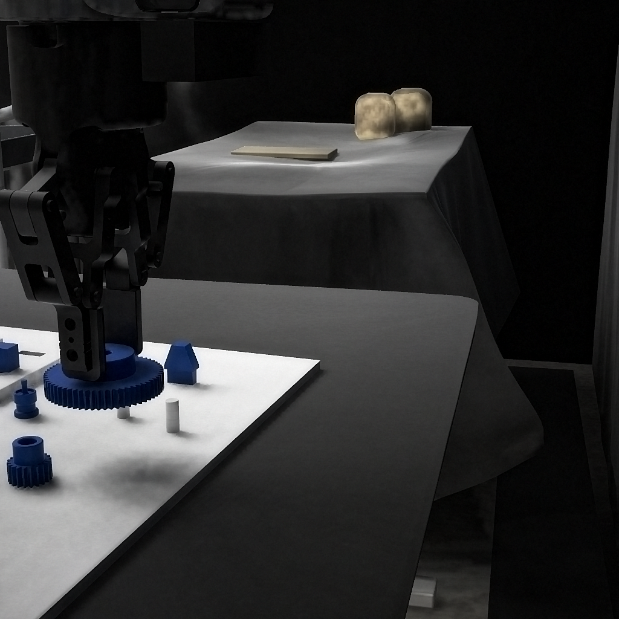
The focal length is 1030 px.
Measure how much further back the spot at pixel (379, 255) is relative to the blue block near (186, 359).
Roughly 3.4 ft.

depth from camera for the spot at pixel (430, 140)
Roughly 7.9 ft.

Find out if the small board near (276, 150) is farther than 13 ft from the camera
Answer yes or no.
No.

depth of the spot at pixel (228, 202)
Roughly 5.7 ft.

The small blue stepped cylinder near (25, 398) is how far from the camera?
Roughly 2.0 ft.

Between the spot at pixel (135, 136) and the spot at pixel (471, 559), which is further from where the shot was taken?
The spot at pixel (471, 559).

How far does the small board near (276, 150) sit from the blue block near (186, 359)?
Roughly 5.3 ft.

